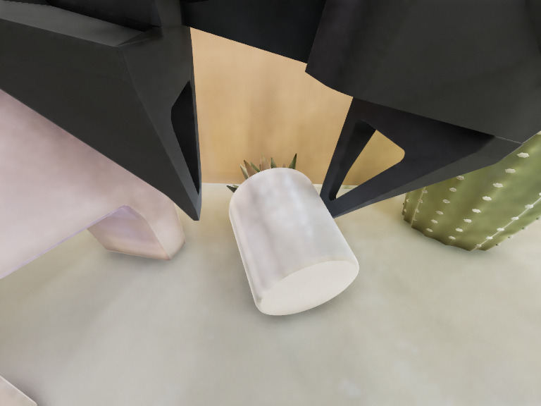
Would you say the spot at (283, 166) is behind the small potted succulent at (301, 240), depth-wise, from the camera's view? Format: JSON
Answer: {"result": true}
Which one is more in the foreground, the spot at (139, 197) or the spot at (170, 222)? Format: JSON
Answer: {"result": "spot at (139, 197)"}
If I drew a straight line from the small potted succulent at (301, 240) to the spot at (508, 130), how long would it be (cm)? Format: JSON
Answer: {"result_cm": 6.6}
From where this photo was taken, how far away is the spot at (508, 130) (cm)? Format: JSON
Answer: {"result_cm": 4.6}
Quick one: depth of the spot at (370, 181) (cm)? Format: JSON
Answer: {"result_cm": 8.1}
